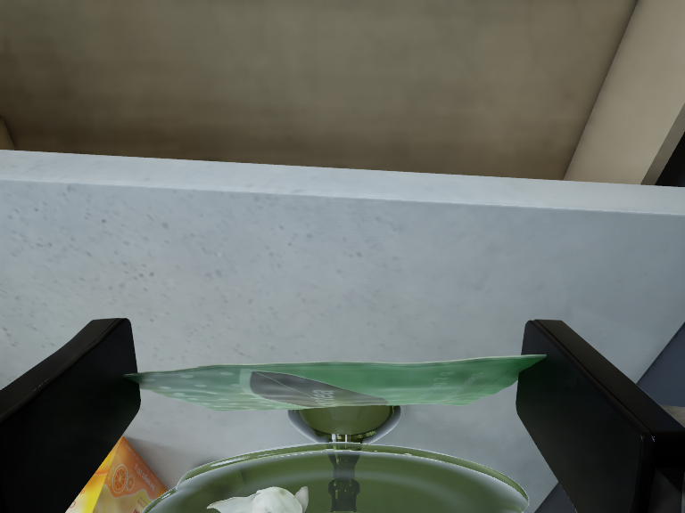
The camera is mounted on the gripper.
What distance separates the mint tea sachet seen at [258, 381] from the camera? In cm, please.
9.4
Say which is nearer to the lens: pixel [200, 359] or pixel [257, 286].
pixel [257, 286]
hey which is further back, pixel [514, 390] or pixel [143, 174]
pixel [514, 390]
